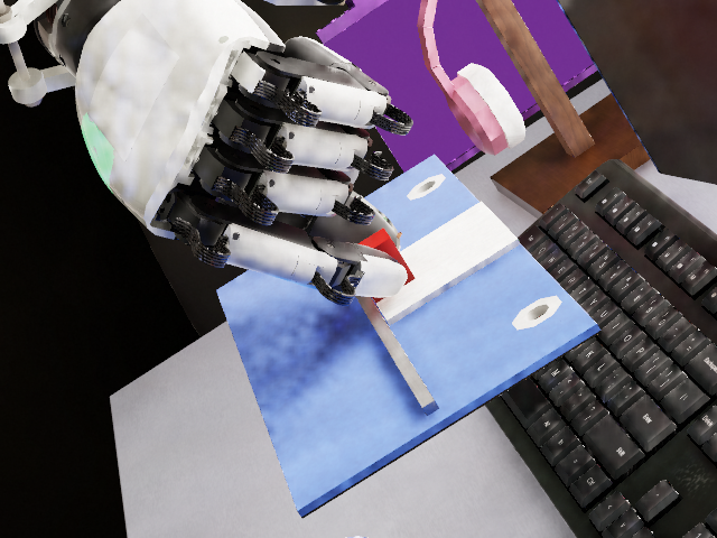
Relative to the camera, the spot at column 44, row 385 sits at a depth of 1.888m.
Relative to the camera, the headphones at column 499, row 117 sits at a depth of 1.140m.
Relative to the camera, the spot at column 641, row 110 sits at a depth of 0.951m.
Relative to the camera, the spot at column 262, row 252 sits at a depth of 0.760m.
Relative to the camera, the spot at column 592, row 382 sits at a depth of 0.947m.
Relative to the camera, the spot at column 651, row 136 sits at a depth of 0.956m.
